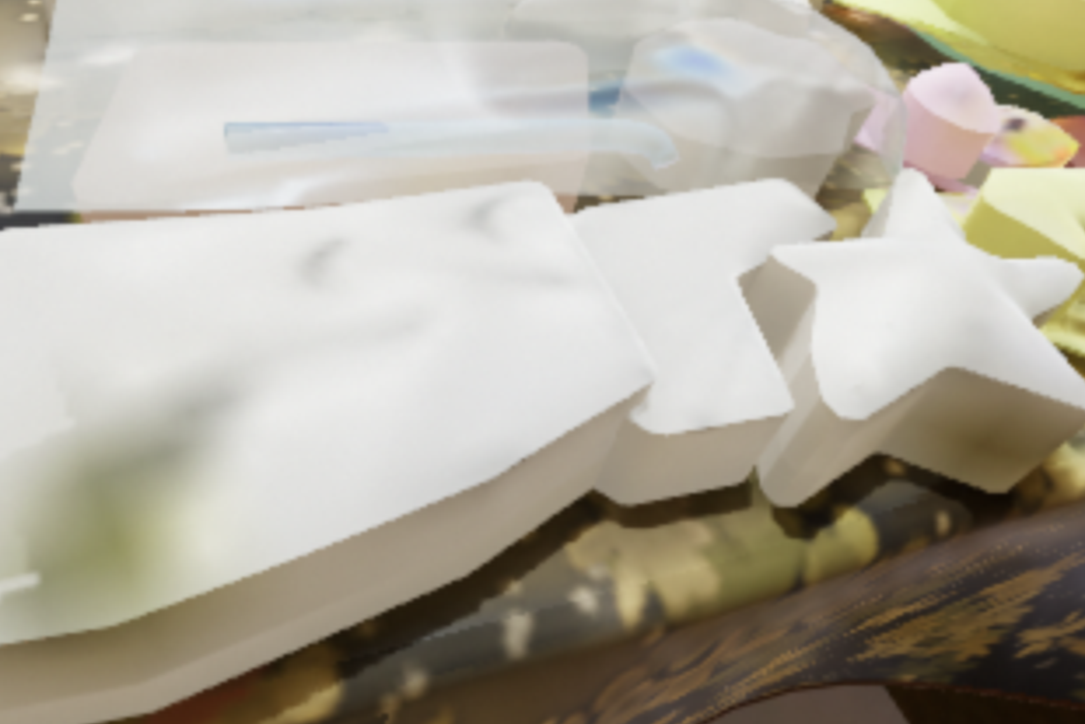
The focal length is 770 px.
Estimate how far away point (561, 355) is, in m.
0.104
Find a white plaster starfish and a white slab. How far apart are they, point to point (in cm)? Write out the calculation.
White plaster starfish: pixel (824, 348), depth ≈ 11.5 cm
White slab: pixel (320, 355), depth ≈ 9.6 cm
Offset across the image ≈ 7.3 cm
Depth offset = 11.5 - 9.6 = 1.9 cm
Straight-line distance = sqrt(offset across the image^2 + depth offset^2) = sqrt(7.3^2 + 1.9^2) = 7.5 cm
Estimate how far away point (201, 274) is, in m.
0.104
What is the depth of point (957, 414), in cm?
12.3
